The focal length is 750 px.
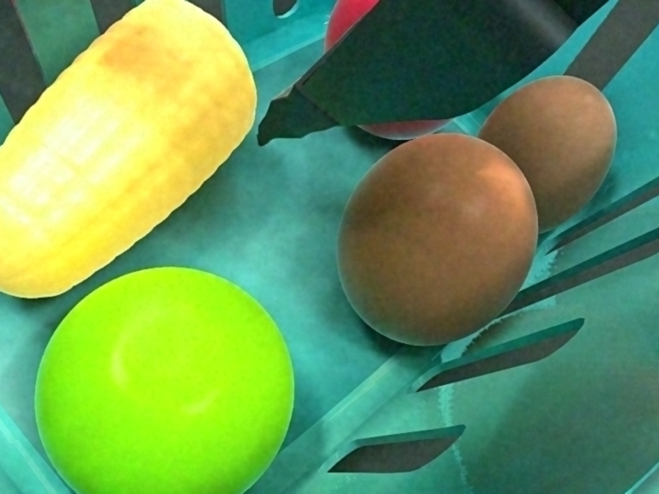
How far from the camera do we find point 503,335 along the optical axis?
0.172 meters

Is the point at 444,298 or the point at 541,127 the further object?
the point at 541,127

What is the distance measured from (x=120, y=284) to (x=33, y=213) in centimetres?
2.5

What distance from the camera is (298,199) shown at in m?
0.226

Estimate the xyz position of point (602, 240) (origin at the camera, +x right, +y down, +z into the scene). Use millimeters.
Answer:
(66, -2, 179)

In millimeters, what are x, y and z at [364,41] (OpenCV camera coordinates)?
(5, -30, 107)

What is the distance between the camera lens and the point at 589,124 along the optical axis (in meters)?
0.186

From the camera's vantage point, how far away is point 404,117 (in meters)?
0.117

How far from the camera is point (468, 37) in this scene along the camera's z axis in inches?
3.60

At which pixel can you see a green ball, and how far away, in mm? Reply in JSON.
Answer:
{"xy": [161, 424], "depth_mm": 142}

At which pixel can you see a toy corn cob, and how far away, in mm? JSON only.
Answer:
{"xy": [38, 243], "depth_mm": 163}

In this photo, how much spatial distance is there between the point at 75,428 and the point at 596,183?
0.141 meters

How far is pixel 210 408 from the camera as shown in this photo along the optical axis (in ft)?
0.477

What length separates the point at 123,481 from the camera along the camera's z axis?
0.144m

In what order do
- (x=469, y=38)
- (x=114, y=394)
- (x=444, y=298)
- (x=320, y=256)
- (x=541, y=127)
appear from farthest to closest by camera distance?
(x=320, y=256) → (x=541, y=127) → (x=444, y=298) → (x=114, y=394) → (x=469, y=38)

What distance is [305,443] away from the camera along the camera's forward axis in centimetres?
19.0

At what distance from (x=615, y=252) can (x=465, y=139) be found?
0.043m

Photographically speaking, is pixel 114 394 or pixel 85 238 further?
pixel 85 238

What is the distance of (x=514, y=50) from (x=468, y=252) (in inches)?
2.89
